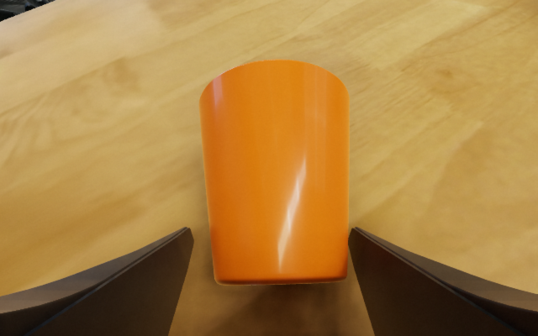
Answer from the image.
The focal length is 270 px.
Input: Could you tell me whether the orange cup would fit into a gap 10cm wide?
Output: yes
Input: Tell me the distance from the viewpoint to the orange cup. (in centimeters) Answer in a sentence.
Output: It's roughly 10.4cm from the lens.
